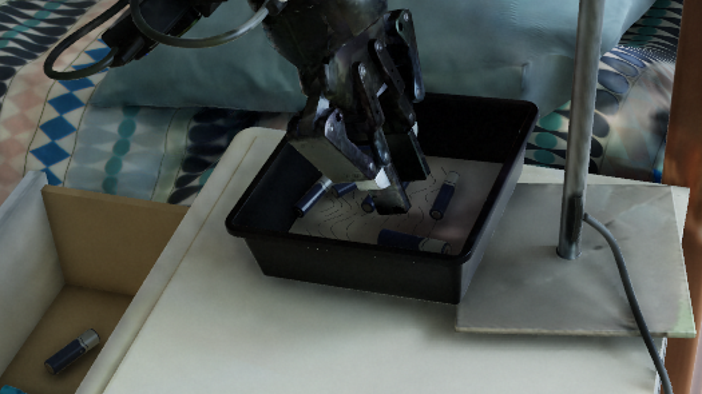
Please report how much more distance separates the camera from the large battery located at x=60, y=358 than from the table lamp cord located at x=657, y=355. In mm, please. Number only.
267
Please report how much more distance separates the camera from the surface at x=88, y=309 than from the small battery located at x=317, y=190. In mm, please. Number only.
198
Please report how much more distance separates the camera from the surface at x=63, y=362 than from the surface at x=190, y=20. In mm, please. Number only.
293
As seen in the photo, which lies farther from the camera: the surface at x=50, y=235 or the surface at x=173, y=26?
surface at x=50, y=235
Camera-to-surface at x=104, y=337 range in mm? Number only.
1092
How far does the surface at x=88, y=309 sit from the table lamp cord located at x=657, y=355 in mm? Number only.
528
